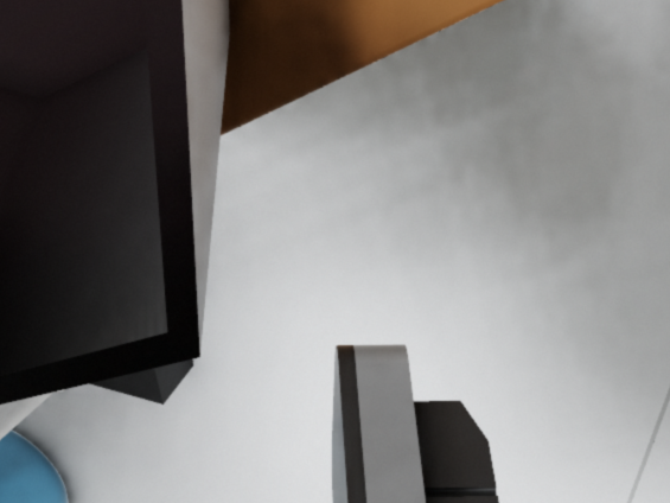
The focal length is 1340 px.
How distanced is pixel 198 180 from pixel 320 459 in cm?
39.7

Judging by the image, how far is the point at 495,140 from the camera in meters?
0.446

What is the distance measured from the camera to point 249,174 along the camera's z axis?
505 mm

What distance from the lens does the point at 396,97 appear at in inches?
17.84

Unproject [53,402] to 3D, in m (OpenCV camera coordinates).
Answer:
(-0.139, 0.075, 0.659)

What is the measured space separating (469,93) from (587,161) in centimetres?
4.4

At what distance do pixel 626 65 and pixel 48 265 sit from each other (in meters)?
0.216

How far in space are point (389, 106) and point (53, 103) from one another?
0.187m

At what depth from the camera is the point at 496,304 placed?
0.490 m

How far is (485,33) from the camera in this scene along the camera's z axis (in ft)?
1.387

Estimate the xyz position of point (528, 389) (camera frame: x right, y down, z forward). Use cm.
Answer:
(7.3, 5.2, 50.9)

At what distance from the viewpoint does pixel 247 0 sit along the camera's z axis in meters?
0.261

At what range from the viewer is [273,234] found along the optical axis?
51.9 centimetres

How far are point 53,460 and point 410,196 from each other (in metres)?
0.304

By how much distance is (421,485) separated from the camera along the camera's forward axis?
0.115m

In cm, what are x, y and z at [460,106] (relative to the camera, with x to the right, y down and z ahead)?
(4.1, -4.8, 44.4)

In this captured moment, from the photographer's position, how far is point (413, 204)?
479mm

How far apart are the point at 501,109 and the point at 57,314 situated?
0.226 metres
